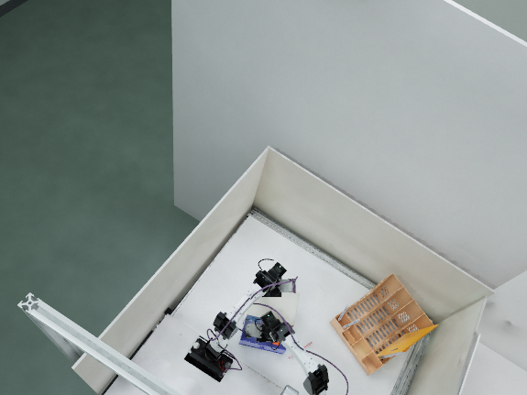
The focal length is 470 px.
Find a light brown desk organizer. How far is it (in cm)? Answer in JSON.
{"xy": [356, 348], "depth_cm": 238.1}
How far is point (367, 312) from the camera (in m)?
2.476
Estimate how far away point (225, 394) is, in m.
2.141
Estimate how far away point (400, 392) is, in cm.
233.8
